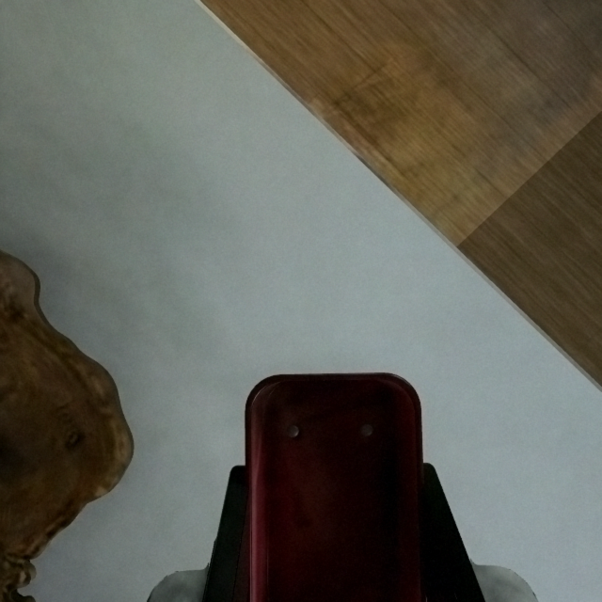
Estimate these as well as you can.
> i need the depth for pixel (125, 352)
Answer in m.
0.189 m
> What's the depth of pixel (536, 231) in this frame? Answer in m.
0.922 m
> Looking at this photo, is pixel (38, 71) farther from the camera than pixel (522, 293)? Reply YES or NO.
NO
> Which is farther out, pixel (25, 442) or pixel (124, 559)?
pixel (124, 559)
